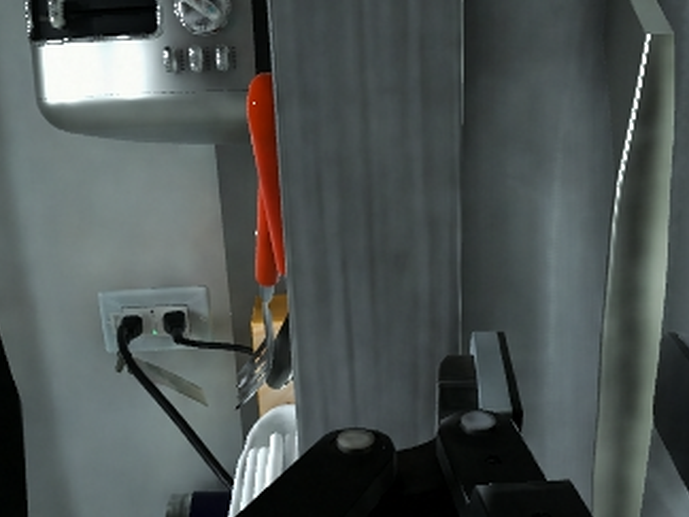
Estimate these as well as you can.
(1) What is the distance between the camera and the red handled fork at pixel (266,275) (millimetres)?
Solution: 332
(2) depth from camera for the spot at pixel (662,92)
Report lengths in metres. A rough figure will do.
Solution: 0.17
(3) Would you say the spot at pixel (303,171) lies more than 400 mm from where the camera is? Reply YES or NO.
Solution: NO
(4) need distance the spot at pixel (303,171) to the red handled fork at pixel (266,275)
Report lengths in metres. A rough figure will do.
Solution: 0.16
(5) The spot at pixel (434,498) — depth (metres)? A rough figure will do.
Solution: 0.12
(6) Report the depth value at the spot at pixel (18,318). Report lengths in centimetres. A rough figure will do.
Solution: 90
